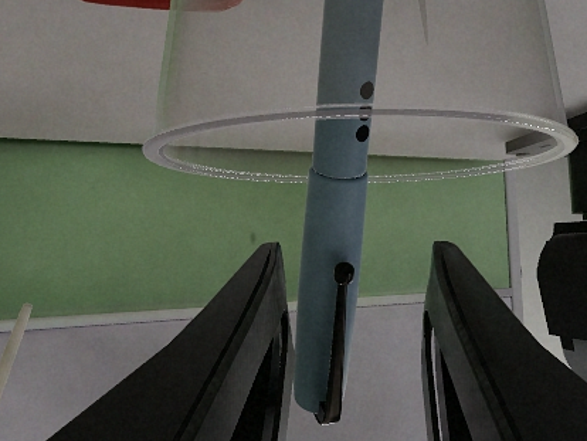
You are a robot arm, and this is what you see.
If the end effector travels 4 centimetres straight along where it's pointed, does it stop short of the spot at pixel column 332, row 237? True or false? False.
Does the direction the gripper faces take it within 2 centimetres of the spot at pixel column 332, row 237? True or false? True.
